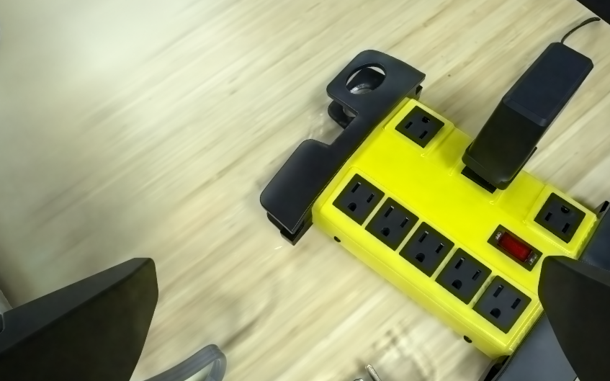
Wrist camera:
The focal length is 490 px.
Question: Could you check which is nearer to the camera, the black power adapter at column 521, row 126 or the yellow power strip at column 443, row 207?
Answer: the black power adapter

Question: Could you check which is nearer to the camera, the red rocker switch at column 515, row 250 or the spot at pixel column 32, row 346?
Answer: the spot at pixel column 32, row 346

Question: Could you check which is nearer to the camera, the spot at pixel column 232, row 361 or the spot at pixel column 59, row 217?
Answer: the spot at pixel column 232, row 361

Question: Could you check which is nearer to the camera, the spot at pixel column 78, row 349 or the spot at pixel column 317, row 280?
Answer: the spot at pixel column 78, row 349

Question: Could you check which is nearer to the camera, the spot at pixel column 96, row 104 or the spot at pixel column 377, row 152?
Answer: the spot at pixel column 377, row 152

